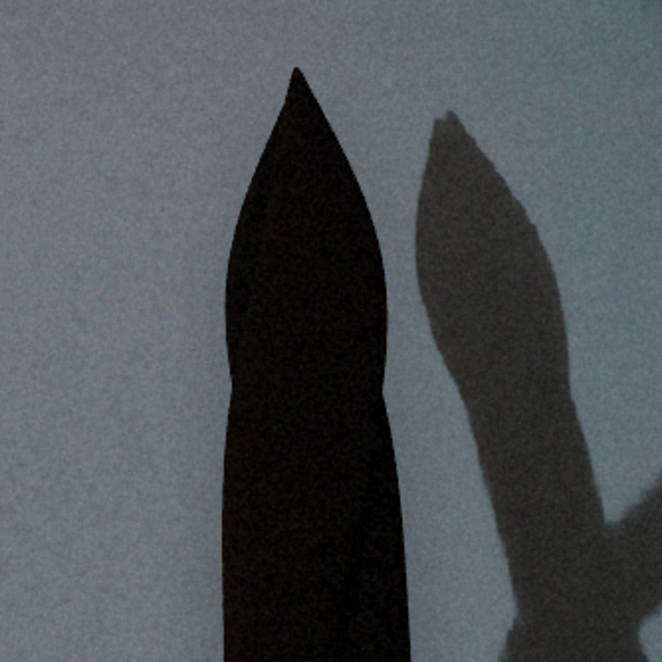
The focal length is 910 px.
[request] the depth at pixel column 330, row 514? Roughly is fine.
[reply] Approx. 9 cm.
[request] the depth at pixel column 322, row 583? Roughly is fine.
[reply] Approx. 8 cm.
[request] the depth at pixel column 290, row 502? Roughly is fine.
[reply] Approx. 9 cm.
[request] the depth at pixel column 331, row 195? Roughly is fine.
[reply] Approx. 12 cm.
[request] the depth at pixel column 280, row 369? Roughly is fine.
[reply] Approx. 10 cm.
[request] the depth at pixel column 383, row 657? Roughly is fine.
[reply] Approx. 8 cm.
